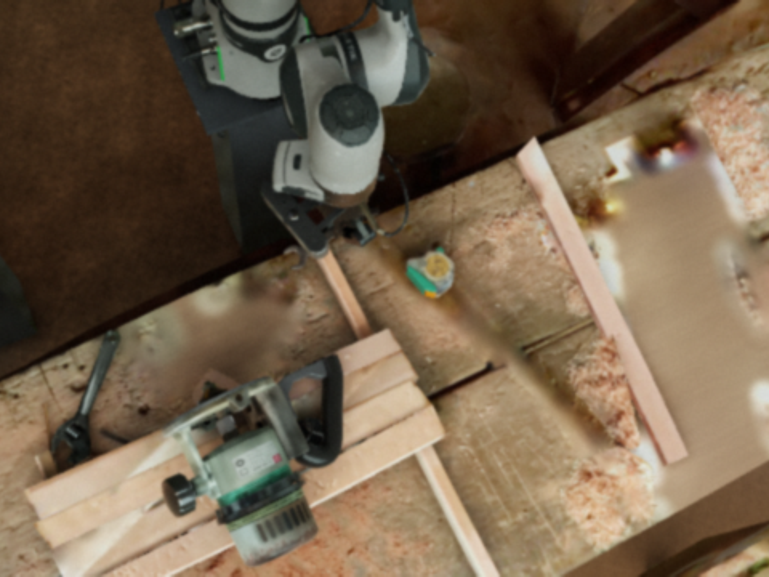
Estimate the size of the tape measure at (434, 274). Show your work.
True span ≈ 6.6 cm
Endpoints: (419, 256), (447, 290)
Apparent span = sqrt((447 - 419)^2 + (290 - 256)^2) = 44 px
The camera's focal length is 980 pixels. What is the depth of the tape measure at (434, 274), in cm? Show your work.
Depth = focal length * true span / apparent span = 980 * 6.6 / 44 = 147.0 cm
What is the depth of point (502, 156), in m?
1.635
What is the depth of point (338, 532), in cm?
135.9
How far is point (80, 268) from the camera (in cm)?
219.4
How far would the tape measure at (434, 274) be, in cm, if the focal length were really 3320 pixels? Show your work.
Depth = focal length * true span / apparent span = 3320 * 6.6 / 44 = 498.0 cm
